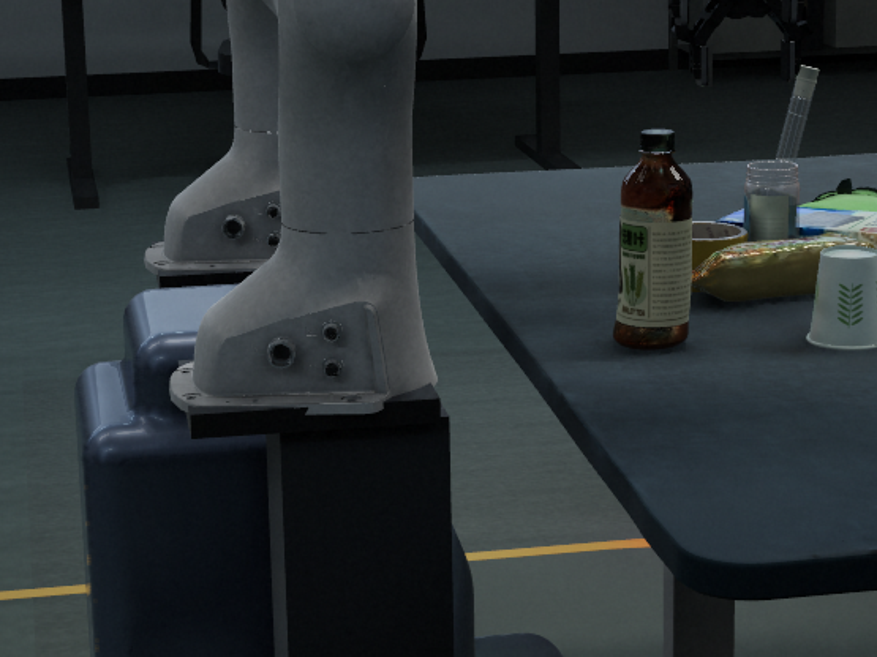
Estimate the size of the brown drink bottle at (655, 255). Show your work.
Physical span ≈ 17.8 cm
Opposite edges: (650, 350), (661, 151)
Apparent span = √((661 − 650)² + (350 − 151)²) = 199 px
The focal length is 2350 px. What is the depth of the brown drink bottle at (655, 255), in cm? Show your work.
Distance = focal length × physical span ÷ apparent span = 2350 × 17.8 ÷ 199 = 210.2 cm
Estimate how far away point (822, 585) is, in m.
1.585
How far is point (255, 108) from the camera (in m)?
2.377
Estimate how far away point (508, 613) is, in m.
3.525
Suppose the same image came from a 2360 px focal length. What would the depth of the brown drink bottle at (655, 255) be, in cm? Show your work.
Distance = focal length × physical span ÷ apparent span = 2360 × 17.8 ÷ 199 = 211.1 cm
